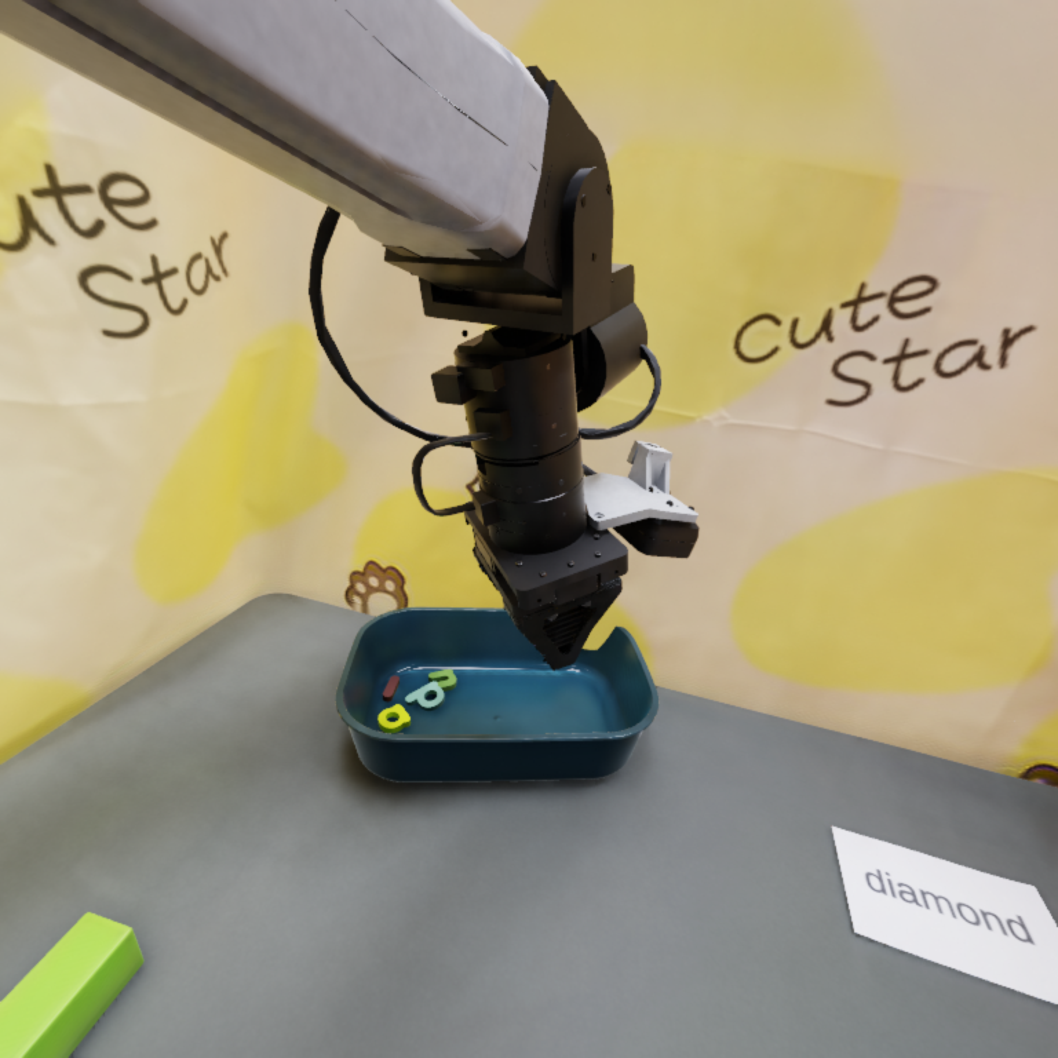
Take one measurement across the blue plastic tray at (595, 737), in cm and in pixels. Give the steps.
Real span ≈ 25.8 cm
Edge pixels: (336, 695), (658, 695)
Span in pixels = 658 - 336 = 322 px
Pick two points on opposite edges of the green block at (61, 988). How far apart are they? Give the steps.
Real span ≈ 4.1 cm
Edge pixels: (34, 967), (98, 1018)
Span in pixels = √((98 - 34)² + (1018 - 967)²) = 82 px
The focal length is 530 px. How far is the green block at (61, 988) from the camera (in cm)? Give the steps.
Distance = focal length · real span / span in pixels = 530 · 4.1 / 82 = 26.5 cm
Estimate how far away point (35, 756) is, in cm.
40.5
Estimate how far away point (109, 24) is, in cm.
9.0
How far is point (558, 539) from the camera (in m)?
0.285
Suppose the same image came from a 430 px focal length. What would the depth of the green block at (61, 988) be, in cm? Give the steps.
Distance = focal length · real span / span in pixels = 430 · 4.1 / 82 = 21.5 cm
